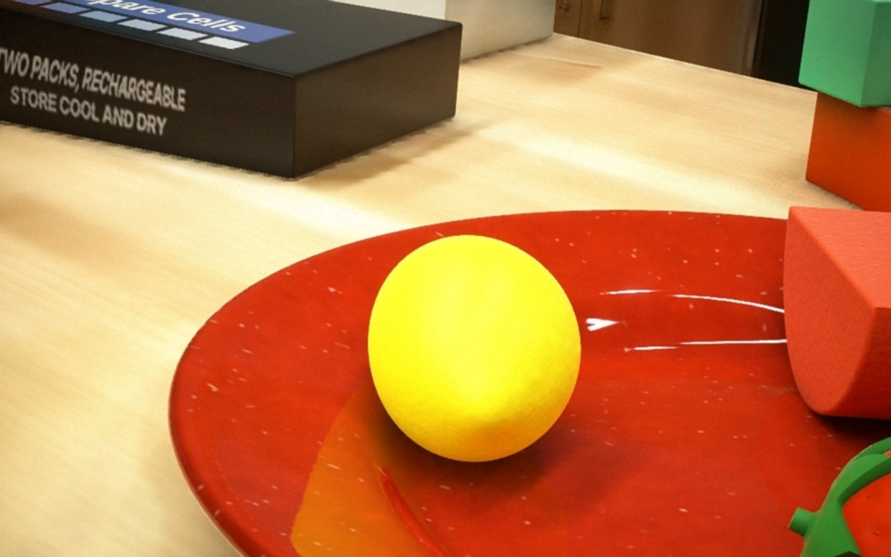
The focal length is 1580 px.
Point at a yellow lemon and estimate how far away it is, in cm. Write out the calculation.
Position in the image: (469, 355)
Edge pixels: (474, 236), (474, 462)
Apparent span = 462 - 236 = 226 px
Actual span ≈ 4.7 cm
Depth = focal length · actual span / apparent span = 1580 · 4.7 / 226 = 32.9 cm
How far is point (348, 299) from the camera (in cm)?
37.5
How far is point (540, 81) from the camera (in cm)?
71.7
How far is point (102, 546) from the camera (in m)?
0.303
